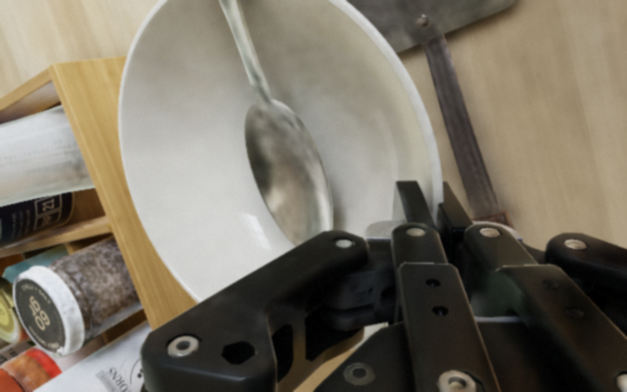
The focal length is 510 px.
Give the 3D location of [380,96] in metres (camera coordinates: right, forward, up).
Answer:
(0.025, 0.189, 0.037)

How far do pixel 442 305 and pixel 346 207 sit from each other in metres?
0.134

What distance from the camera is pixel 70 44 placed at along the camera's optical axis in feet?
1.159

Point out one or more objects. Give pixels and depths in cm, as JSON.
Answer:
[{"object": "small jar", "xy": [47, 298], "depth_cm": 28.3}, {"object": "spoon", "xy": [282, 141], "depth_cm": 20.6}]

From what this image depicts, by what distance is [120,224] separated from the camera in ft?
0.990

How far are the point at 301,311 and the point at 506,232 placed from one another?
5.5cm

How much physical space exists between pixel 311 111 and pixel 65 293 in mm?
175

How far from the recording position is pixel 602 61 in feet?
0.632

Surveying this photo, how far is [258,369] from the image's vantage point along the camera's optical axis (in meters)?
0.082

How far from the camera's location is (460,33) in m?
0.216

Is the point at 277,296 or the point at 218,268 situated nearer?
the point at 277,296

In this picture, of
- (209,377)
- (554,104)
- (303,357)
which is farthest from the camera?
(554,104)

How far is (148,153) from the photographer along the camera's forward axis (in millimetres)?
227

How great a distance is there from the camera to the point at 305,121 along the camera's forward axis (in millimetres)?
223

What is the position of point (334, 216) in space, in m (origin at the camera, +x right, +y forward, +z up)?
(0.009, 0.228, -0.009)

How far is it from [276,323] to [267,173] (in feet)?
0.395

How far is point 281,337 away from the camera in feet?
0.361

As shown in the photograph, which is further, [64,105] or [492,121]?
[64,105]
